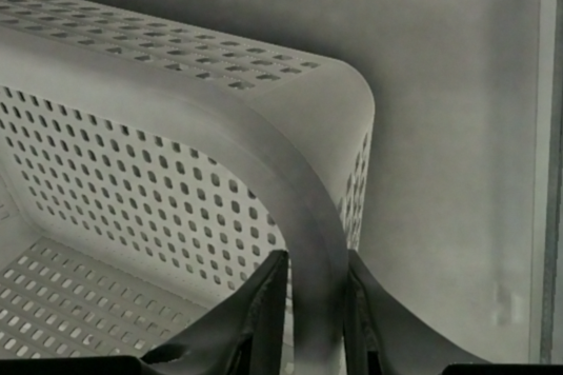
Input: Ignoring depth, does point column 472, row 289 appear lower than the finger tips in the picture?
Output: yes
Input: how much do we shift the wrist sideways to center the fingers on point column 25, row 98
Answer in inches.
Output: left by 7.1
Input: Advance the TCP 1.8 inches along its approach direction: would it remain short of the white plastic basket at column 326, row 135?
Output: no
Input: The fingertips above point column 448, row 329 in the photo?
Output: yes
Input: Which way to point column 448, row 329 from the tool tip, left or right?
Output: right
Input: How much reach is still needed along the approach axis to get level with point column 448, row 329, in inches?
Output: 1.2
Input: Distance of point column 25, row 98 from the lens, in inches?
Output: 11.9
